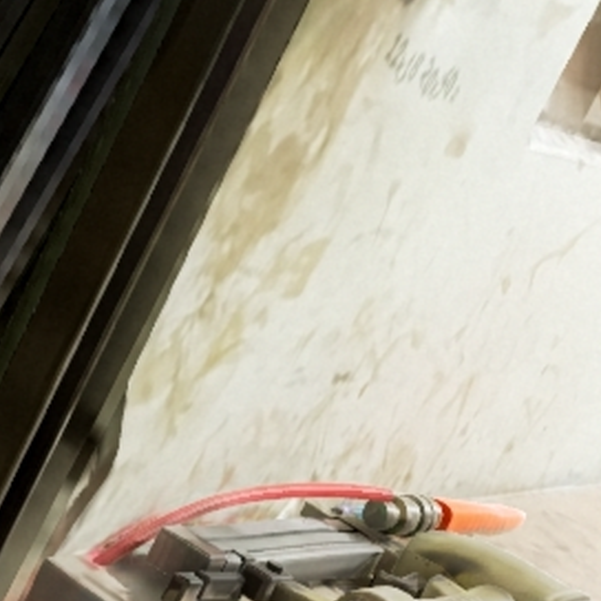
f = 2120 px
| depth of the orange air hose attachment at pixel (409, 511) | 107.3 cm |
| camera depth of the point at (434, 286) | 110.4 cm |
| measured depth of the point at (540, 122) | 114.9 cm |
| estimated 3D distance, the orange air hose attachment at pixel (409, 511) to the point at (540, 122) | 22.8 cm |
| dist the point at (281, 332) to the point at (34, 244) | 12.6 cm |
| range to the point at (281, 332) | 98.3 cm |
| measured depth of the point at (533, 593) | 101.8 cm |
